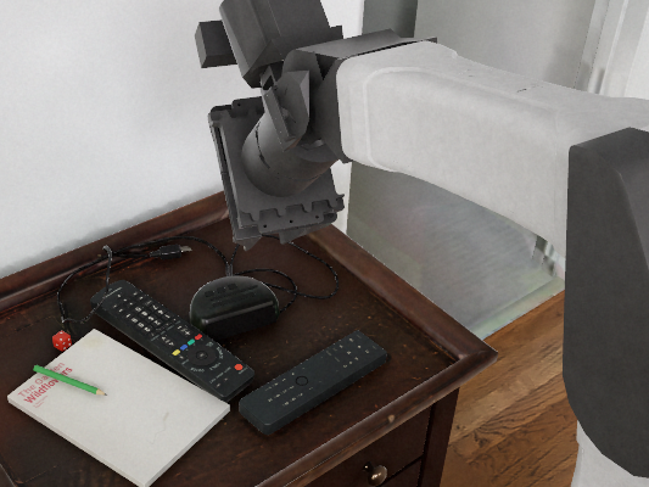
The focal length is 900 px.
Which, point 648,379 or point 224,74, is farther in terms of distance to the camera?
point 224,74

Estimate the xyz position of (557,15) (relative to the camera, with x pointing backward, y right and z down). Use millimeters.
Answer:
(-2032, 526, -516)

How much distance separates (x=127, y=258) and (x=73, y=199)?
0.10 m

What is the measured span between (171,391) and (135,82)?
14.70 inches

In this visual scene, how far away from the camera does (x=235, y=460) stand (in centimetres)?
88.2

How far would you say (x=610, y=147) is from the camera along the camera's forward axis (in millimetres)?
309

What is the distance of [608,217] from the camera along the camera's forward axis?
1.014ft

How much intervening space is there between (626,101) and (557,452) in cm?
150.6

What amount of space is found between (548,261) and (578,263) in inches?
74.04

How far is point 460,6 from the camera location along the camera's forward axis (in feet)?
7.83

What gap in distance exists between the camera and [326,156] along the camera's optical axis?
22.13 inches

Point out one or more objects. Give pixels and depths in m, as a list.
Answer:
- green writing utensil (68, 380): 0.934 m
- white notepad (161, 427): 0.898 m
- black cord (122, 256): 1.088 m
- black remote (191, 351): 0.962 m

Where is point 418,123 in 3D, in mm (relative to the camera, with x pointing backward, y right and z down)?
(-431, 45, -57)

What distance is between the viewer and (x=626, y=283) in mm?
311

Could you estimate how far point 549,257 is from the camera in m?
2.15

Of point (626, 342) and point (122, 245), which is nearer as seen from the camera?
point (626, 342)

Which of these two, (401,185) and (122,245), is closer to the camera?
(122,245)

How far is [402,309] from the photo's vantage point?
105.1 cm
